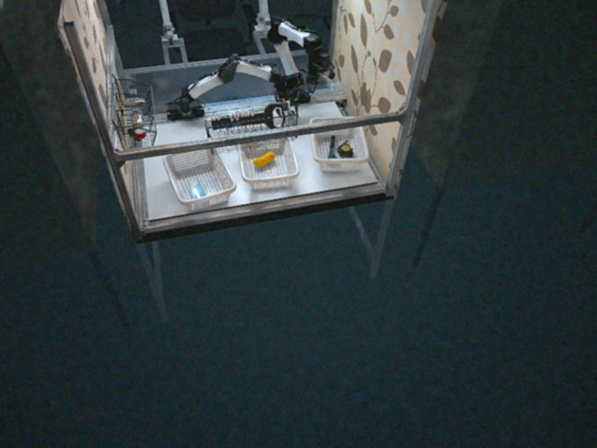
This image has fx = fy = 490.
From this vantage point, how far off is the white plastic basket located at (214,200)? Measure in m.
2.18
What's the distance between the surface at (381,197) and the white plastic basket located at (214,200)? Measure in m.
0.82
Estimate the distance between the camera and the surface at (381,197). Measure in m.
2.40
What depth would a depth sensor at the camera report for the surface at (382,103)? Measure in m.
2.33
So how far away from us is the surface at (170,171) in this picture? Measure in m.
2.26
